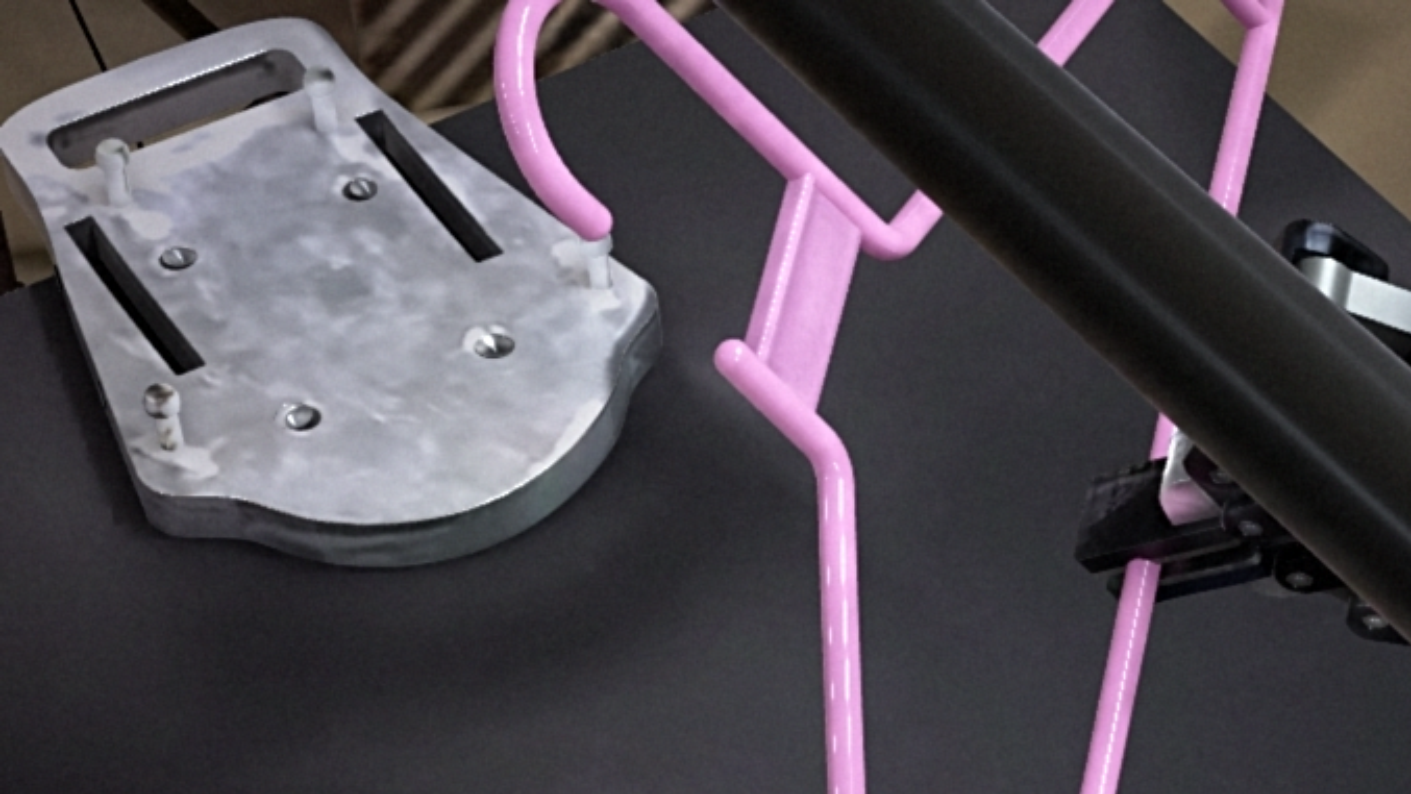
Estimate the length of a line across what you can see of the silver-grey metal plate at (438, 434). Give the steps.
True span ≈ 17.1 cm
Edge pixels: (97, 392), (539, 207)
Span in the image = √((539 - 97)² + (392 - 207)²) = 479 px
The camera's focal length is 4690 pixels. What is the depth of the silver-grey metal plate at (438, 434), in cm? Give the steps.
Distance from the camera = focal length × true span / span in the image = 4690 × 17.1 / 479 = 167.4 cm
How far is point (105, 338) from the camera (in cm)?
162.3
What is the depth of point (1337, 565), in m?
0.48
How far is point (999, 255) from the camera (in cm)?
51.7
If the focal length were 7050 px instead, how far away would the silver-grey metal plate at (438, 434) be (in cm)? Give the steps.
Distance from the camera = focal length × true span / span in the image = 7050 × 17.1 / 479 = 251.7 cm
